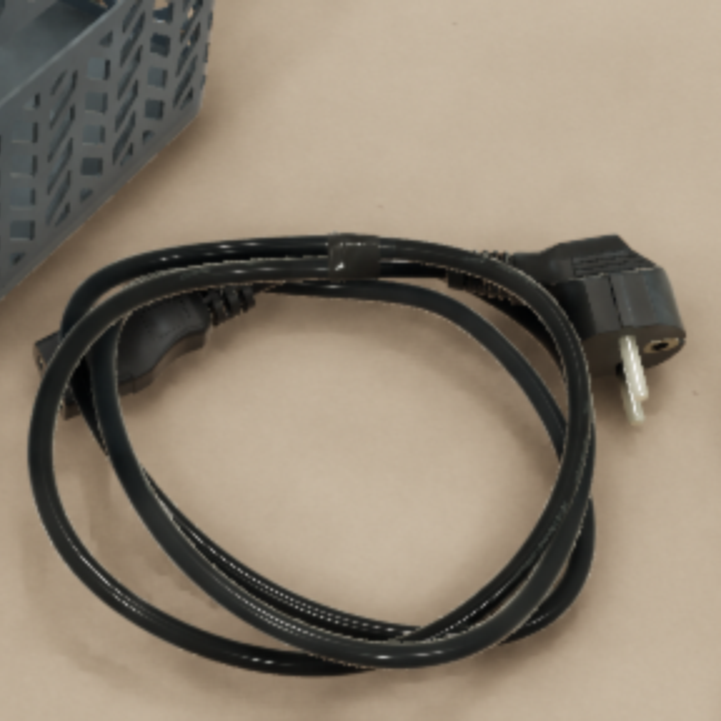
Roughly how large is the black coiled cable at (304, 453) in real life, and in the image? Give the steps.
True span ≈ 15.0 cm
Opposite edges: (27, 451), (595, 456)
Apparent span = √((595 - 27)² + (456 - 451)²) = 568 px
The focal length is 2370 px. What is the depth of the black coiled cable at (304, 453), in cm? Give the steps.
Depth = focal length · true span / apparent span = 2370 · 15.0 / 568 = 62.6 cm
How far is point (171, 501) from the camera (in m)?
0.61
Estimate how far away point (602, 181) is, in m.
0.76
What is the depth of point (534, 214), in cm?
73.9
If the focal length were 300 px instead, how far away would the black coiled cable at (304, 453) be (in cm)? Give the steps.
Depth = focal length · true span / apparent span = 300 · 15.0 / 568 = 7.9 cm
